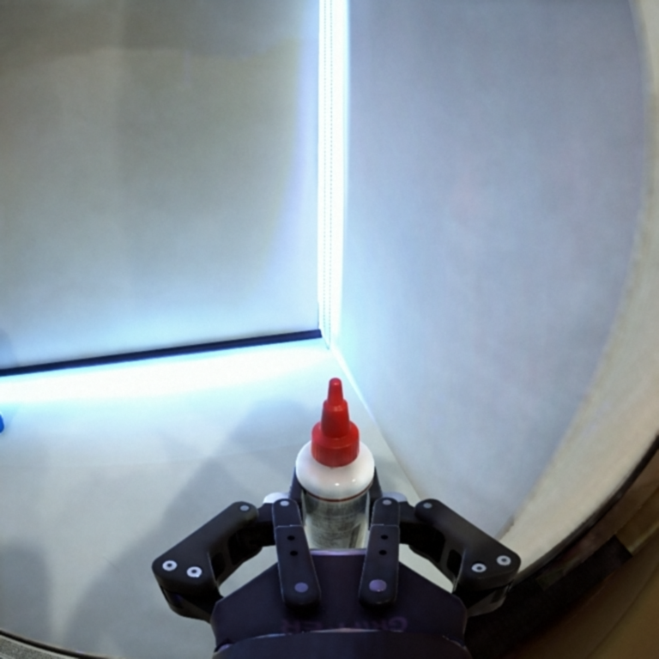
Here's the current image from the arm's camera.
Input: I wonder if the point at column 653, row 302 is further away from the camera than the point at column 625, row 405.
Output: No
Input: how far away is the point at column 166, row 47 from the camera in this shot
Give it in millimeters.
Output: 267 mm
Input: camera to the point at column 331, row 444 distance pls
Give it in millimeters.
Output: 138 mm
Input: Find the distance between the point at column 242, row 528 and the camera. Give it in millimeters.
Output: 121 mm
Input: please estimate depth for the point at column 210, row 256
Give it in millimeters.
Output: 426 mm
